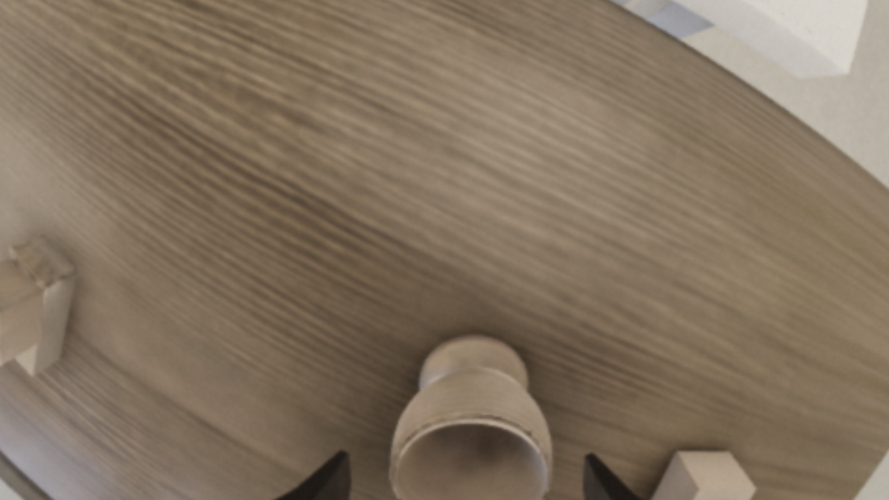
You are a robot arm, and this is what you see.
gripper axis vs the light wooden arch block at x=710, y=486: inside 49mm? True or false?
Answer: False
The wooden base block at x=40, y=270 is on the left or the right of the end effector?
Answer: left
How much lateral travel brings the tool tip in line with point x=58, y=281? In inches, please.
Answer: left by 7.2
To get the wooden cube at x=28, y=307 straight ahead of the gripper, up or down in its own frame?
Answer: up
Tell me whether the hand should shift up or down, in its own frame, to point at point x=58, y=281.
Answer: up
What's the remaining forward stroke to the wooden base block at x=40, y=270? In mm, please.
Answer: 21
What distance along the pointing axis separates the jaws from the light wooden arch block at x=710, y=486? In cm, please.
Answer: 3.2
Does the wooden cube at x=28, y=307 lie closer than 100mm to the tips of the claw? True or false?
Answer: False
